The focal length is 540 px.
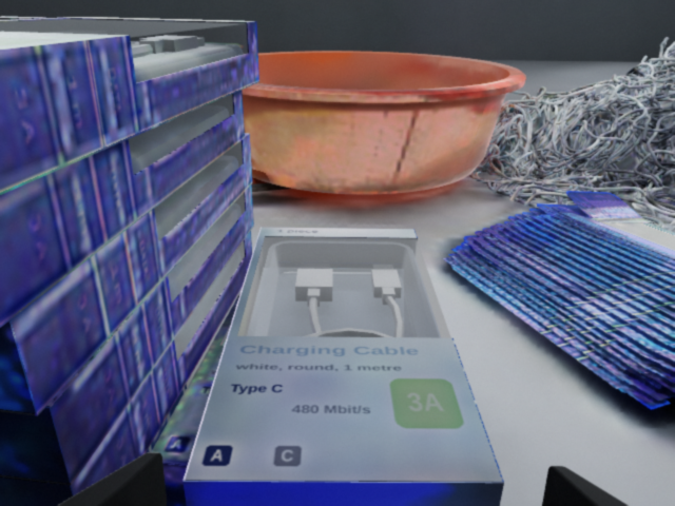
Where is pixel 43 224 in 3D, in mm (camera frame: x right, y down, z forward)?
(-53, -5, 98)

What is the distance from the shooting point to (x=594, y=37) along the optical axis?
1761 mm

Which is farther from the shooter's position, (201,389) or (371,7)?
(371,7)

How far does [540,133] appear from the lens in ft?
1.994

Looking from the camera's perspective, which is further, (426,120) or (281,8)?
(281,8)

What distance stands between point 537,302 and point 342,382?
217 millimetres

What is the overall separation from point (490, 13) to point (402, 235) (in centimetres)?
172.8

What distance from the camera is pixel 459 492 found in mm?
119

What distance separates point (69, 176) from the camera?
0.104m

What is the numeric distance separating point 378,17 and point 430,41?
188 mm

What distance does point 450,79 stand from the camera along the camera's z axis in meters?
0.680

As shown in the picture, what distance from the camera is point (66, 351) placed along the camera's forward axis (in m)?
0.108

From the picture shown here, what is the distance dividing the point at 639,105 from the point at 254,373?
54.2 centimetres

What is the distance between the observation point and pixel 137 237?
13.3 cm

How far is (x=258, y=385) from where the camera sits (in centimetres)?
14.6

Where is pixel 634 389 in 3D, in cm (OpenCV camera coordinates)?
(14.4, 6.6, 26.2)

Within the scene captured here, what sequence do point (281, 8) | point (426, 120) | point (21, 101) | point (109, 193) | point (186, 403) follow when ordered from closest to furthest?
point (21, 101) → point (109, 193) → point (186, 403) → point (426, 120) → point (281, 8)
